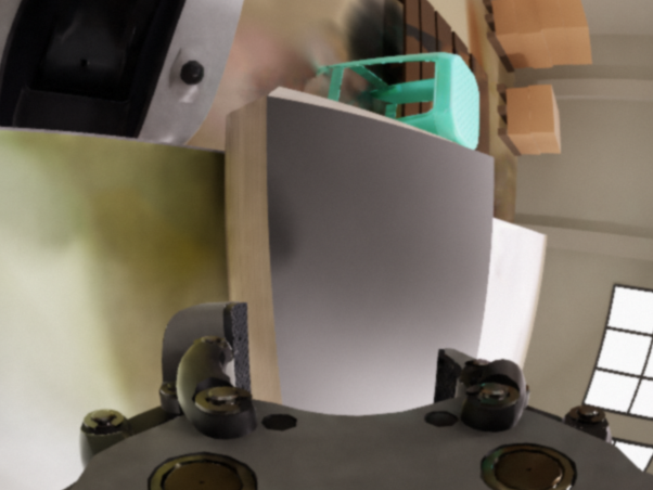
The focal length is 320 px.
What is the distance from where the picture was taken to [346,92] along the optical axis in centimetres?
129.9

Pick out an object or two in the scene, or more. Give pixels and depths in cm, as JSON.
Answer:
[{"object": "green plastic stool", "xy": [455, 115], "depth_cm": 85.3}]

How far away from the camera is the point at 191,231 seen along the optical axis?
0.149 m

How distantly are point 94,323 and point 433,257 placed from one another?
0.192 metres

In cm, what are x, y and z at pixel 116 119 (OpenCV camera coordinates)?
(-43.1, -25.4, 52.1)

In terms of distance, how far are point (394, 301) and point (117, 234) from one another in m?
0.142

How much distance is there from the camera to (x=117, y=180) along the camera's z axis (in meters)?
0.120

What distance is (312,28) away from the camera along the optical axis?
1.116 meters

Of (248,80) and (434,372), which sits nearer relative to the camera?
(434,372)

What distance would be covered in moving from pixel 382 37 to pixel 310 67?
604 millimetres

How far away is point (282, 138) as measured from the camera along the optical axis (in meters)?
0.105

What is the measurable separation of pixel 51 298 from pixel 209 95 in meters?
0.573

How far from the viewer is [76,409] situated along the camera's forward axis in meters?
0.108

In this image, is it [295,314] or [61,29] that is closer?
[295,314]

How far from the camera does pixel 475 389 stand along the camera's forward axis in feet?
0.146

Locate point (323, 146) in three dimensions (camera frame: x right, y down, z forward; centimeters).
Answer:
(-0.1, -3.8, 11.8)

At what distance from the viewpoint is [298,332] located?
0.121 meters

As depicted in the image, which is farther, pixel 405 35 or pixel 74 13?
pixel 405 35
